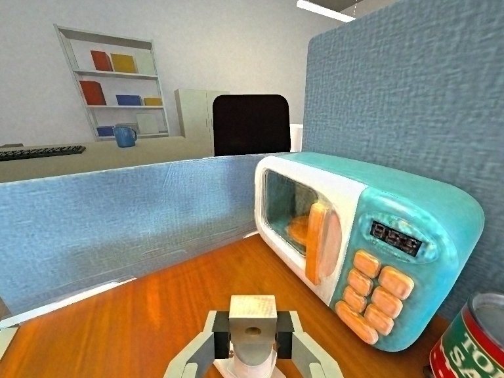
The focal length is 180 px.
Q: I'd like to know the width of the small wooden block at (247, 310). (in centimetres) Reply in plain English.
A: For the small wooden block at (247, 310), the width is 2.9 centimetres.
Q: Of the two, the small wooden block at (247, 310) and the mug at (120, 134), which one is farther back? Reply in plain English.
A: For the small wooden block at (247, 310) versus the mug at (120, 134), the deeper object is the mug.
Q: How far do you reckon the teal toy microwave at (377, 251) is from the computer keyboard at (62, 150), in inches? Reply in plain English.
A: distance from the teal toy microwave at (377, 251) to the computer keyboard at (62, 150) is roughly 44.3 inches
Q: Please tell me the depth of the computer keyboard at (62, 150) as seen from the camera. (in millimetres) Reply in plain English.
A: The computer keyboard at (62, 150) lies at roughly 759 millimetres from the camera.
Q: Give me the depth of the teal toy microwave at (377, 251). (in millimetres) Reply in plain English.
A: The range from the camera to the teal toy microwave at (377, 251) is 139 millimetres.
